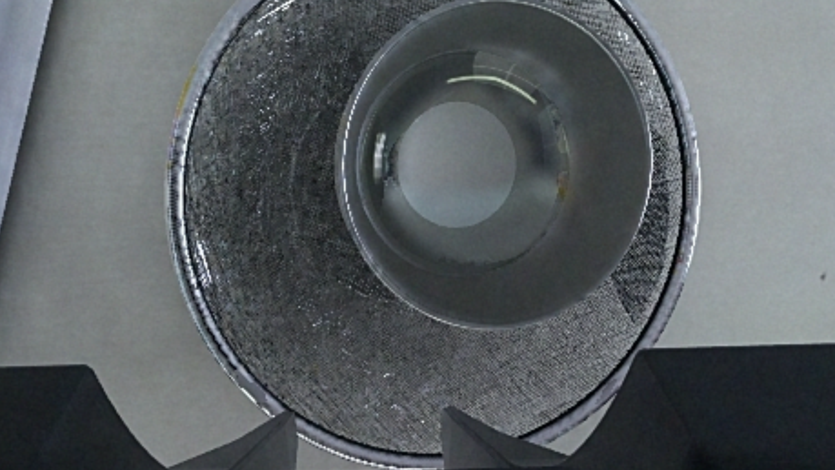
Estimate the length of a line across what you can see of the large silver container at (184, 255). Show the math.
Physical size: about 21.9 cm
Opposite edges: (169, 248), (694, 126)
Size in pixels = sqrt((694 - 169)^2 + (248 - 126)^2) = 539 px
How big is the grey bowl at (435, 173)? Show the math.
Physical size: about 13.5 cm
Opposite edges: (378, 278), (611, 45)
Size in pixels = sqrt((611 - 378)^2 + (278 - 45)^2) = 330 px
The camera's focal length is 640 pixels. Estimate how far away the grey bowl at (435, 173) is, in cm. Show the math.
Depth = focal length * physical size / size in pixels = 640 * 13.5 / 330 = 26.2 cm
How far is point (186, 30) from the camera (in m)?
0.294
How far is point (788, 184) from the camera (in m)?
0.378
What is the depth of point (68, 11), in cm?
28.2
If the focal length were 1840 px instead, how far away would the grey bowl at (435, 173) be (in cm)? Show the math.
Depth = focal length * physical size / size in pixels = 1840 * 13.5 / 330 = 75.3 cm
